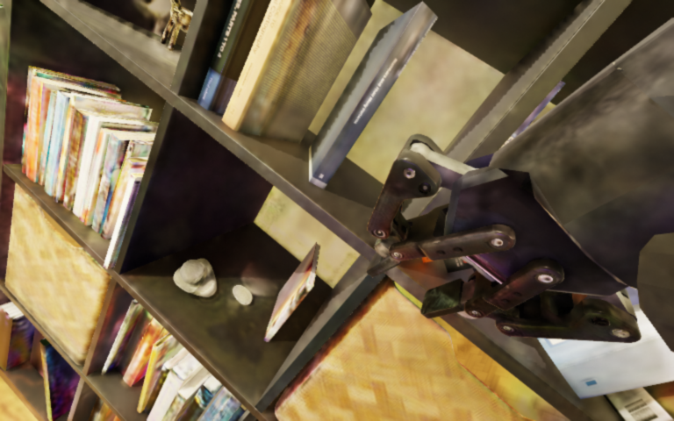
**Ranking the paperback located at x=283, y=308 and the tan book located at x=326, y=29 by distance from the camera, which comes out farther?**
Farther: the paperback

**Work out which of the spot at x=39, y=95 and the spot at x=586, y=296 is closer to the camera.**
Going with the spot at x=586, y=296.

**Which is closer to where the photo was taken from, the spot at x=43, y=114 or the spot at x=430, y=328?**
The spot at x=430, y=328 is the nearer one.

**Estimate the distance between the camera and the spot at x=168, y=378.**
Approximately 49.7 cm.

